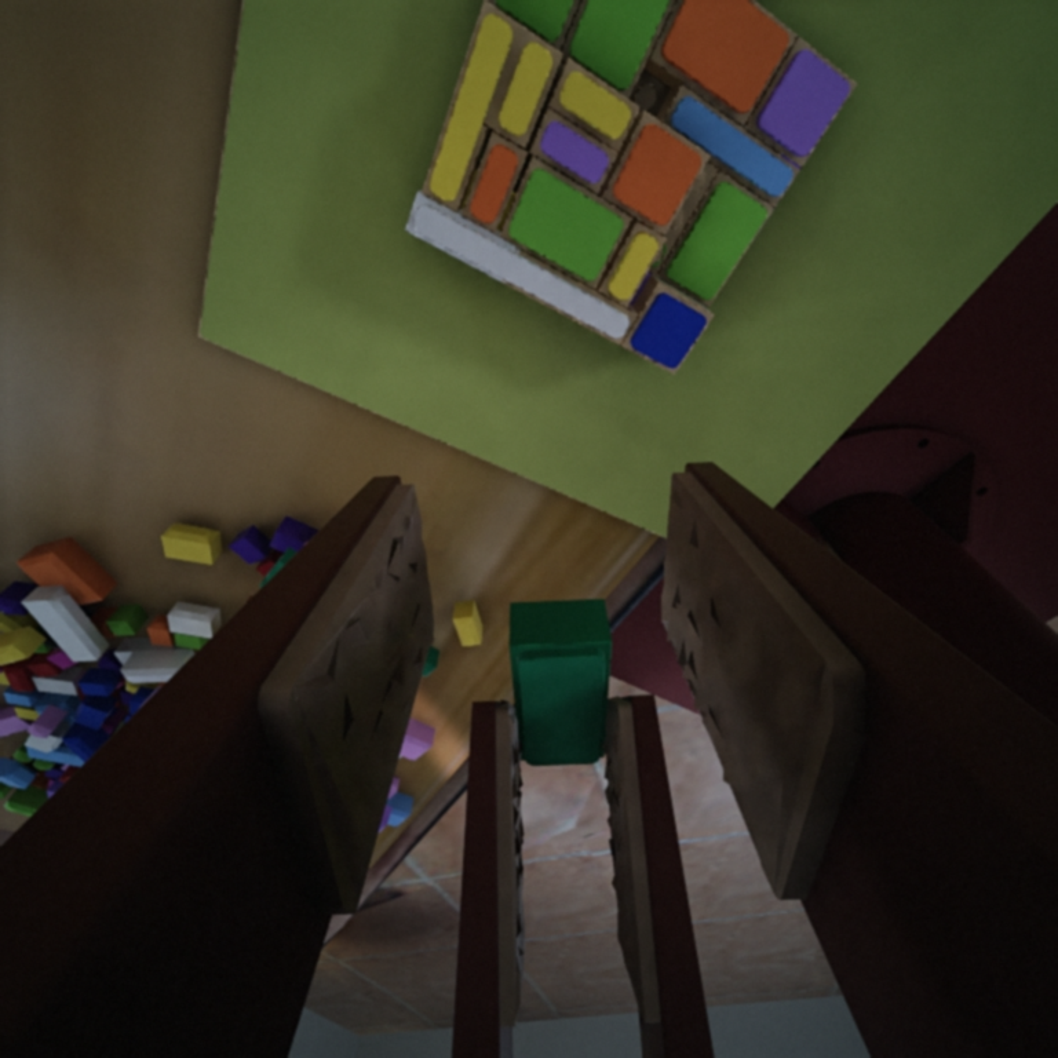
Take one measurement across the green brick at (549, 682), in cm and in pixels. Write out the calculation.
True span ~ 1.6 cm
Endpoints: (512, 684), (608, 680)
Span in the image = sqrt((608 - 512)**2 + (684 - 680)**2) = 96 px
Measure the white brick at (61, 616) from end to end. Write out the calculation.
True span ~ 3.4 cm
Endpoints: (37, 588), (98, 658)
Span in the image = sqrt((98 - 37)**2 + (658 - 588)**2) = 93 px
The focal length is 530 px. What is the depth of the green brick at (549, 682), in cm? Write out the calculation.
Depth = focal length * true span / span in the image = 530 * 1.6 / 96 = 8.8 cm
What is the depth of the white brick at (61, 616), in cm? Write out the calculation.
Depth = focal length * true span / span in the image = 530 * 3.4 / 93 = 19.4 cm
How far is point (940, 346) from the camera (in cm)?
40.0
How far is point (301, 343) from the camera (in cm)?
15.2
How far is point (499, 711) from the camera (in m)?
0.080
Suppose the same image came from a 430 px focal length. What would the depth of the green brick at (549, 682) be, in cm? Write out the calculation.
Depth = focal length * true span / span in the image = 430 * 1.6 / 96 = 7.2 cm
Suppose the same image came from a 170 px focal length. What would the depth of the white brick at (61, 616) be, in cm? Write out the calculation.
Depth = focal length * true span / span in the image = 170 * 3.4 / 93 = 6.2 cm
